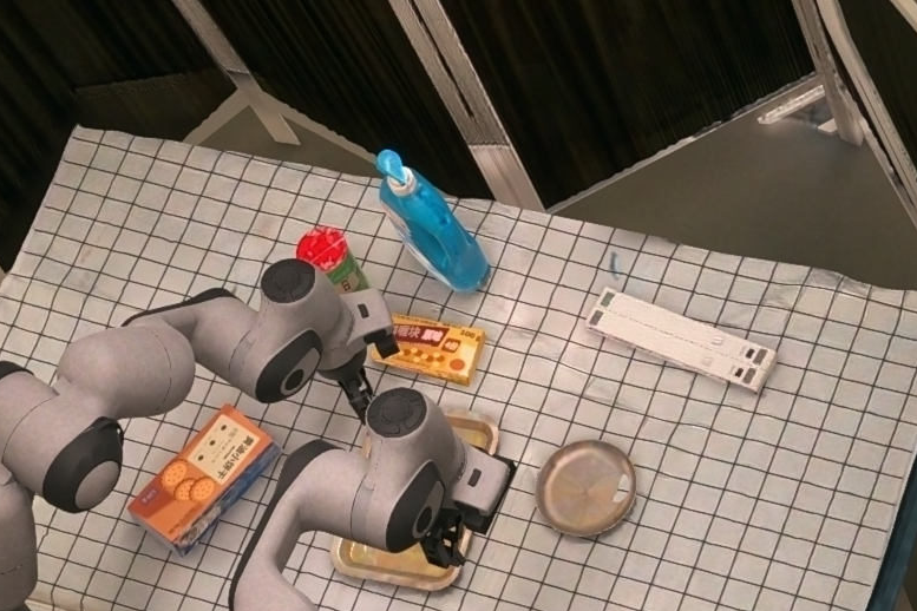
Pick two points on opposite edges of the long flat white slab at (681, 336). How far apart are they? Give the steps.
Real size ≈ 6.4 cm
Edge pixels: (672, 363), (689, 318)
Size in pixels = √((689 − 672)² + (363 − 318)²) = 48 px
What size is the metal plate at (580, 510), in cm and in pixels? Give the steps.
Real size ≈ 13.8 cm
Edge pixels: (548, 524), (623, 450)
Size in pixels = √((623 − 548)² + (524 − 450)²) = 105 px
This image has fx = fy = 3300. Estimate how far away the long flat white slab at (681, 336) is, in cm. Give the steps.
Depth = focal length × real size / size in pixels = 3300 × 6.4 / 48 = 440.0 cm
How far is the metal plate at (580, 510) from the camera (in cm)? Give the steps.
Depth = focal length × real size / size in pixels = 3300 × 13.8 / 105 = 433.7 cm
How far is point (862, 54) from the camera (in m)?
4.04
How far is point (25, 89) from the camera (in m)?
4.93
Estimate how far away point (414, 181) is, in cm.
433.0
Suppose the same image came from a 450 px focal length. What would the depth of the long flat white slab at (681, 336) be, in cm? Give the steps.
Depth = focal length × real size / size in pixels = 450 × 6.4 / 48 = 60.0 cm
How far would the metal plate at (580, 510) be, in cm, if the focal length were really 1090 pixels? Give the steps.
Depth = focal length × real size / size in pixels = 1090 × 13.8 / 105 = 143.3 cm
